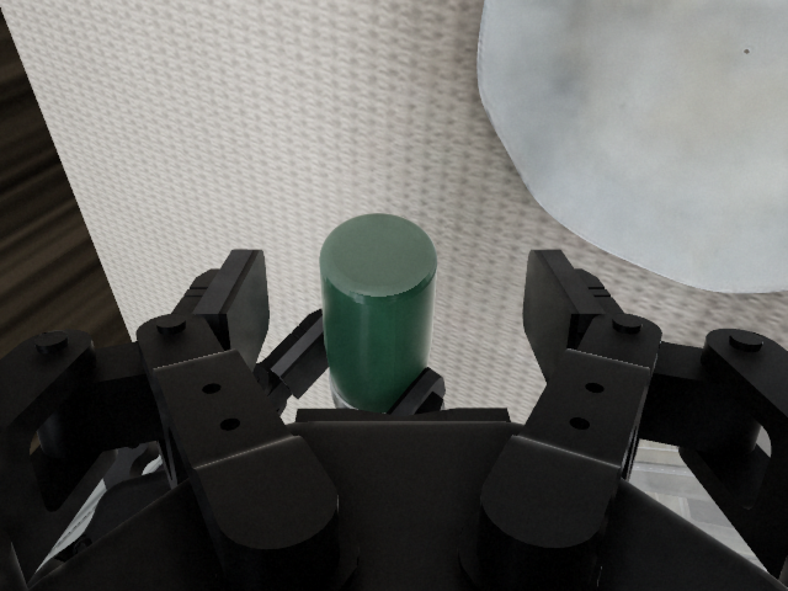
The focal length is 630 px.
In the direction the fingers point, how far is the green bottle seen at <394, 323> ahead of the jaws?
[A] 1.6 centimeters
[B] 1.0 centimeters
[C] 2.6 centimeters
-> C
Tell me whether the spot at <331, 319> is left or right of the end effector.
[A] left
[B] right
-> A
How should the TCP move, along its own three axes, to reach the spot at <539, 140>?
[A] left by 7.0 centimeters, up by 0.2 centimeters and forward by 16.0 centimeters
[B] right by 7.0 centimeters, up by 0.2 centimeters and forward by 16.0 centimeters
-> B
